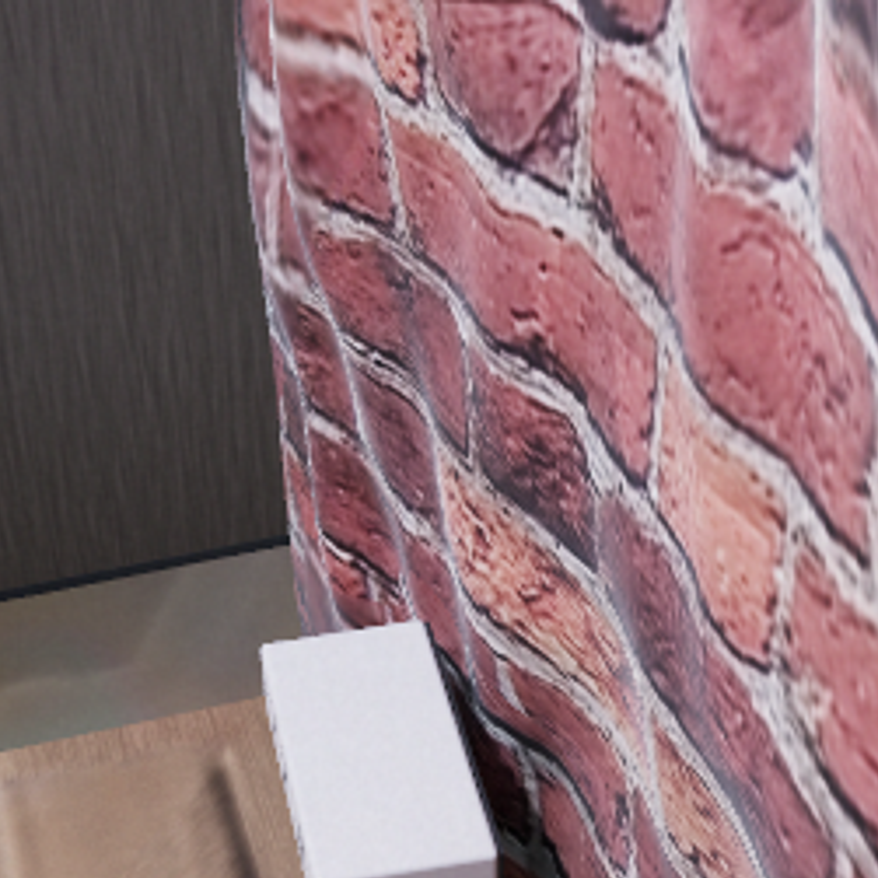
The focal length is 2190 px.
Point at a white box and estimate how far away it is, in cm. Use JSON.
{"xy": [334, 697], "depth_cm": 91.6}
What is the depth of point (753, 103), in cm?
53.3
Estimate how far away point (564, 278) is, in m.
0.70
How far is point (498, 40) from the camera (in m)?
0.69
